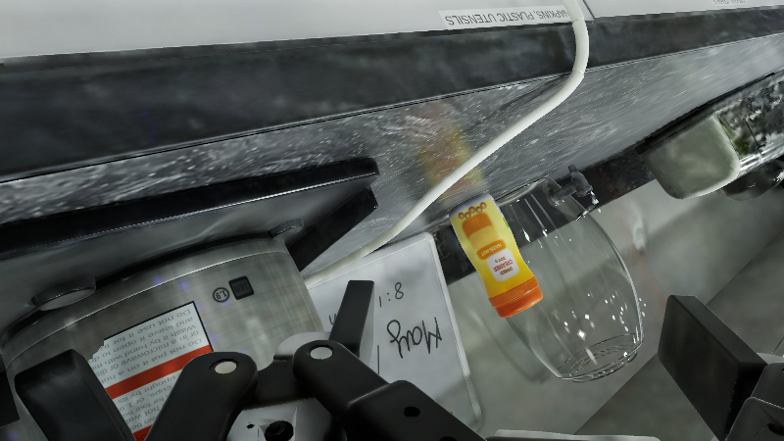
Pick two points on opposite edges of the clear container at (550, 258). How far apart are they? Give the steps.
True size ≈ 35.5 cm
Edge pixels: (520, 187), (602, 377)
Size in pixels = √((602 − 520)² + (377 − 187)²) = 207 px
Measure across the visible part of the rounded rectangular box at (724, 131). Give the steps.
True size ≈ 16.7 cm
Edge pixels: (710, 104), (747, 173)
Size in pixels = √((747 − 710)² + (173 − 104)²) = 78 px
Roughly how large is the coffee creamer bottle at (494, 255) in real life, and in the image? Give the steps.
True size ≈ 13.6 cm
Edge pixels: (466, 200), (511, 288)
Size in pixels = √((511 − 466)² + (288 − 200)²) = 99 px
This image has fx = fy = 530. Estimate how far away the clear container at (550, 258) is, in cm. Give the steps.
Distance from the camera = focal length × true size / size in pixels = 530 × 35.5 / 207 = 90.9 cm
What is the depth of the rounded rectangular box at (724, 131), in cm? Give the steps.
Distance from the camera = focal length × true size / size in pixels = 530 × 16.7 / 78 = 113.5 cm
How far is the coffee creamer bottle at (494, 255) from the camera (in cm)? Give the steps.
Distance from the camera = focal length × true size / size in pixels = 530 × 13.6 / 99 = 72.8 cm
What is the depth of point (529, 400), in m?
0.995
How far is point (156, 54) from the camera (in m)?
0.218
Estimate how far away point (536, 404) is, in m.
1.000
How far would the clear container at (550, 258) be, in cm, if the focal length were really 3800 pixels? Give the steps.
Distance from the camera = focal length × true size / size in pixels = 3800 × 35.5 / 207 = 651.7 cm
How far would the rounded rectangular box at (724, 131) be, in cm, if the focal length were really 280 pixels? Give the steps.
Distance from the camera = focal length × true size / size in pixels = 280 × 16.7 / 78 = 59.9 cm
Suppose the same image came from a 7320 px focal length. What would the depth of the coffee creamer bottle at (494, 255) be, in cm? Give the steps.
Distance from the camera = focal length × true size / size in pixels = 7320 × 13.6 / 99 = 1005.6 cm
